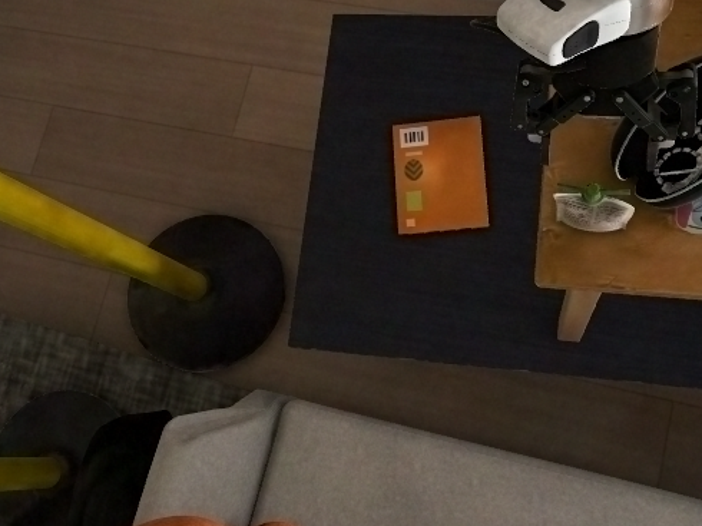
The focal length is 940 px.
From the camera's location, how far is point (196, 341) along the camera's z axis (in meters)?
1.994

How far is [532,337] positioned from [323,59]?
92.5 cm

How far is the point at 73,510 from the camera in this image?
5.023ft

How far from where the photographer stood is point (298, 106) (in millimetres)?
2116

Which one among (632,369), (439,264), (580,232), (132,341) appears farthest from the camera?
(132,341)

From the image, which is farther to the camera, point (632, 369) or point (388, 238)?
point (388, 238)

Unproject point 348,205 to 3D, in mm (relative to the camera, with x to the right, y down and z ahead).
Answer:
(-4, -98, 1610)

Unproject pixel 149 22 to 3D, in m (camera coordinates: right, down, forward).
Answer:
(-0.485, -0.580, 2.248)

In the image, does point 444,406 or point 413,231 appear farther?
point 444,406

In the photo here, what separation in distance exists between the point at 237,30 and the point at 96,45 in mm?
358

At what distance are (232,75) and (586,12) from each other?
1595 mm

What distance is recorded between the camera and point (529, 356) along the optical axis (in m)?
1.494

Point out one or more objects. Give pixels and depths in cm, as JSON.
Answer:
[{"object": "pouch", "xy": [566, 208], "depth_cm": 93.2}, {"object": "book", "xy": [423, 174], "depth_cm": 158.8}, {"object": "barrier post", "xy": [218, 281], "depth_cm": 199.3}]

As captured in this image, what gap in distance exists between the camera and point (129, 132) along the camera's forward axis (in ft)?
7.193

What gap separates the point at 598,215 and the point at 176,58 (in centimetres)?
151.2

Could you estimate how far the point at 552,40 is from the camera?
0.658 metres

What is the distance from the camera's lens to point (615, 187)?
986mm

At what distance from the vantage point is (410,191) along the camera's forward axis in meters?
1.586
